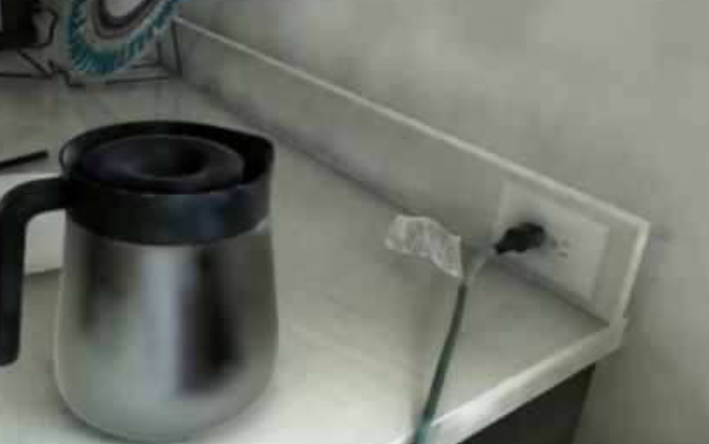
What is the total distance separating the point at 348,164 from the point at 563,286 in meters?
0.34

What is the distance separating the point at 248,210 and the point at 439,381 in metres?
0.20

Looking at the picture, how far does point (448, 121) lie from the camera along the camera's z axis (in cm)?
78.5

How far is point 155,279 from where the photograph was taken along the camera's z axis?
1.316ft

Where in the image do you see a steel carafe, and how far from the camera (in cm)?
(191, 265), 40.4 cm

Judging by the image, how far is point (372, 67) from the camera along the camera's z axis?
0.87m

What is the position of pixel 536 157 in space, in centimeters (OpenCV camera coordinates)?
(18.8, -6.8, 69.9)

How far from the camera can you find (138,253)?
1.297 feet

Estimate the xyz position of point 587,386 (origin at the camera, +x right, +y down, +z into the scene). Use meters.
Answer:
(0.238, 0.167, 0.704)

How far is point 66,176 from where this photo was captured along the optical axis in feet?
1.31

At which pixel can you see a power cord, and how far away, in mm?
(529, 233), 660 mm

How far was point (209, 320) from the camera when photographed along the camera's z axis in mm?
422

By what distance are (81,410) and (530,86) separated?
1.644 feet

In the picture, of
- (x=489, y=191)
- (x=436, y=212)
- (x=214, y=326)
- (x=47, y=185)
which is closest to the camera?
(x=47, y=185)

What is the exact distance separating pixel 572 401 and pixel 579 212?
19.9 cm

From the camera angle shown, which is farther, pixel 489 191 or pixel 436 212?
pixel 436 212

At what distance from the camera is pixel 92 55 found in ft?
3.80

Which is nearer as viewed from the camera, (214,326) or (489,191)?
(214,326)

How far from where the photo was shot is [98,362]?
0.42 metres
